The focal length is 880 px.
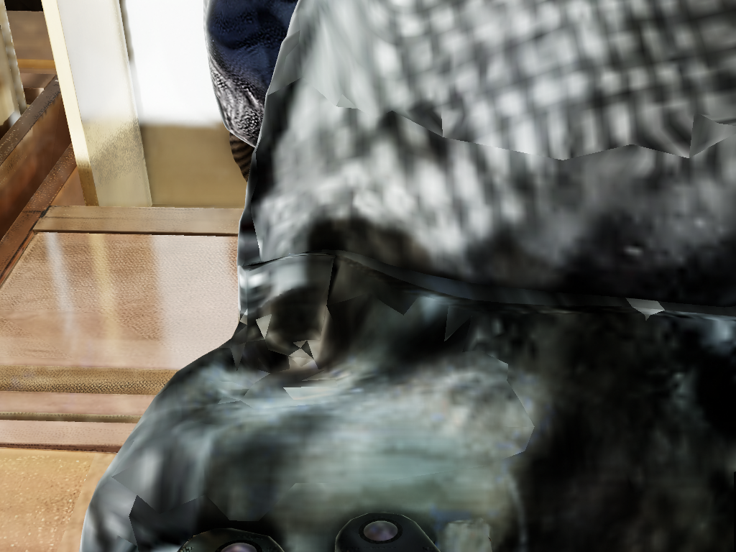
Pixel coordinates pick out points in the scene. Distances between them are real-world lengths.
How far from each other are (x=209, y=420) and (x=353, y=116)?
5.9 centimetres

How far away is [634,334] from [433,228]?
38 millimetres

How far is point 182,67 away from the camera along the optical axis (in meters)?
0.851

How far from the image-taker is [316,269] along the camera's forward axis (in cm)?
16.0

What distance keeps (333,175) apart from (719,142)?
2.54 inches

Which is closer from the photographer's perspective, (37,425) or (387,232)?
(387,232)

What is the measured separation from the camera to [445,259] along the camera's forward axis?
15.1 centimetres

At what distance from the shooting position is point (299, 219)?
0.157 m

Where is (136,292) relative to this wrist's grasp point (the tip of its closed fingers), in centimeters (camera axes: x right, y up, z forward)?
(-19.9, 2.3, 45.5)

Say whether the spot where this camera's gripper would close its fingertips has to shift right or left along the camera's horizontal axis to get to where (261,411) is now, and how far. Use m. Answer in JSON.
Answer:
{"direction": "left", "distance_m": 0.050}

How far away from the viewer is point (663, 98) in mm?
144

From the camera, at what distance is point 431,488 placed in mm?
125

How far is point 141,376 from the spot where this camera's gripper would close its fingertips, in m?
0.427

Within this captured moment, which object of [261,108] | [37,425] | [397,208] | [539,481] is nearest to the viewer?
[539,481]

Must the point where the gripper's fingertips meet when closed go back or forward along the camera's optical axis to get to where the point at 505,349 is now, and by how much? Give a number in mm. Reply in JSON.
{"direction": "back", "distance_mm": 28}

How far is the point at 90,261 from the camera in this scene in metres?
0.655

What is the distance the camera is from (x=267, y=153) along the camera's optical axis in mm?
146

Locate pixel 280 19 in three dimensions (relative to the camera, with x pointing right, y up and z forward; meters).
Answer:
(-0.069, 0.202, 0.689)

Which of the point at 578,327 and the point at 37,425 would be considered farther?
the point at 37,425

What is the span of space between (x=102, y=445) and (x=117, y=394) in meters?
0.055

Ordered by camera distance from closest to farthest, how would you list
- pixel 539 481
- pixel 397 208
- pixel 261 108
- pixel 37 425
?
pixel 539 481 → pixel 397 208 → pixel 37 425 → pixel 261 108

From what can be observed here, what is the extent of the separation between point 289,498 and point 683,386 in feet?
0.219

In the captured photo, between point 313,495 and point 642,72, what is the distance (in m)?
0.087

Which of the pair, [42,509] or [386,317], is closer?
[386,317]

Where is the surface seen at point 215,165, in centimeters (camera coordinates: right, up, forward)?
(-15.8, 11.4, 91.0)

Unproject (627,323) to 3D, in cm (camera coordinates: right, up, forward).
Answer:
(4.2, -0.8, 14.1)

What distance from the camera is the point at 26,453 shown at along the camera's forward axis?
392mm
